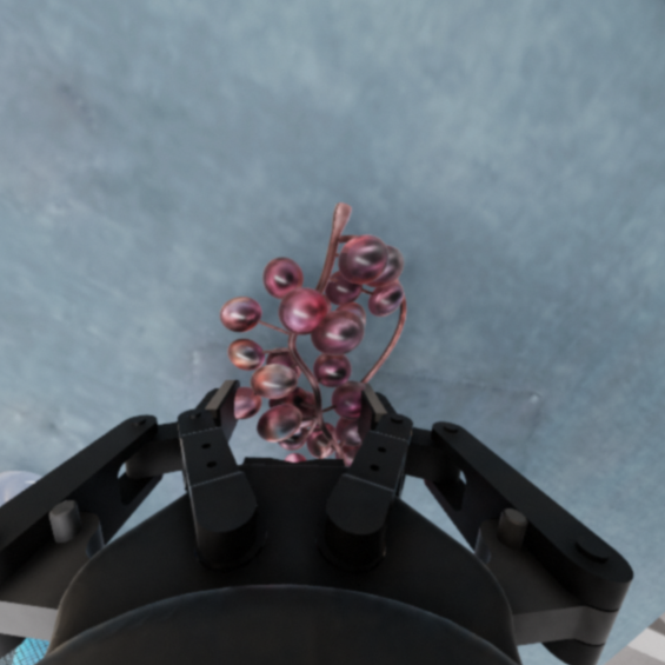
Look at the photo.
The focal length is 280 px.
Query: What's the 3D distance point 253,399 to point 146,633 in mm?
Result: 120
Query: I'd like the distance from the camera to point 293,352. (Unit: mm)
Result: 130
Query: Give me the depth of point 146,633. (Unit: mm)
Result: 22
Query: is point 419,454 nearer to camera compared to point 493,569
Reply YES or NO.
Result: NO
